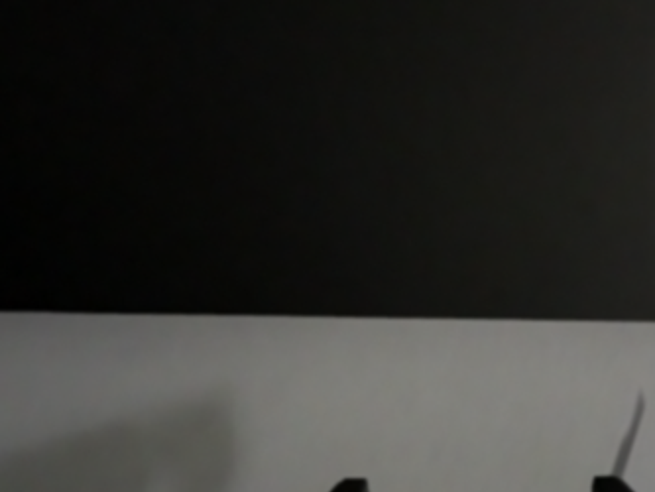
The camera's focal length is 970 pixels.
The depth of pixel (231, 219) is 12.3 centimetres.
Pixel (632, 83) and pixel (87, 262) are 14.1 centimetres apart.
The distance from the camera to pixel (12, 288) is 10.3 centimetres.
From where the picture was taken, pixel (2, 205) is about 9.9 centimetres away.
